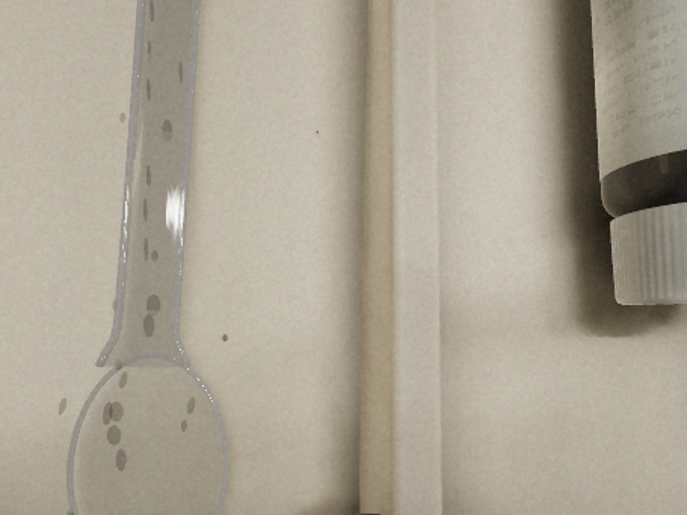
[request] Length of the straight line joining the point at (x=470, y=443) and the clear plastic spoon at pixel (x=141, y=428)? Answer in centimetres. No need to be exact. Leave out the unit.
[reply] 6
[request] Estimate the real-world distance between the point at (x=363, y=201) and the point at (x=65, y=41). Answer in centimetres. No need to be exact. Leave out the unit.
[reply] 6
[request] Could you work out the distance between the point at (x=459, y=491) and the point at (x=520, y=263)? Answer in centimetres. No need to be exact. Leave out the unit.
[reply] 4
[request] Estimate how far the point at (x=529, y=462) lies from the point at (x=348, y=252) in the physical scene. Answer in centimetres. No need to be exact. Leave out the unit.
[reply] 5
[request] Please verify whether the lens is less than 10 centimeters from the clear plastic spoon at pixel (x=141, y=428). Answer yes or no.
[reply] Yes.
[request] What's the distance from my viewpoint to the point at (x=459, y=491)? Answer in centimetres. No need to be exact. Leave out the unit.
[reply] 7
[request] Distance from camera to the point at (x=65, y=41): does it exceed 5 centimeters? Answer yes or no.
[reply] Yes.
